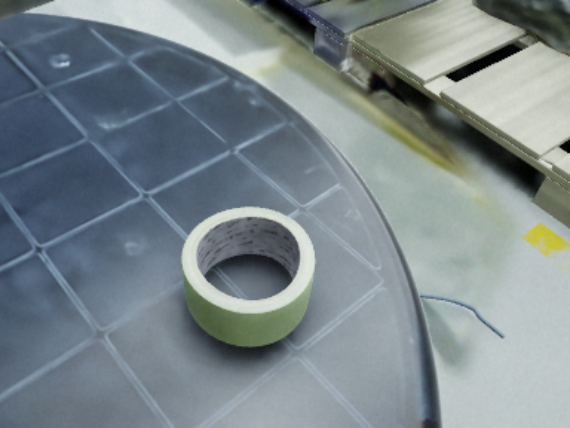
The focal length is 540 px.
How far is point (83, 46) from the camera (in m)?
0.660
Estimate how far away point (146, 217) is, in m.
0.480
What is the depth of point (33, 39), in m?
0.665
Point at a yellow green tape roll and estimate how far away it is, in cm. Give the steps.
Location: (260, 225)
Endpoints: (247, 208), (247, 346)
Span in pixels = 346 - 208 = 138 px
Real span: about 10.5 cm
Distance = focal length * real span / span in pixels = 540 * 10.5 / 138 = 41.1 cm
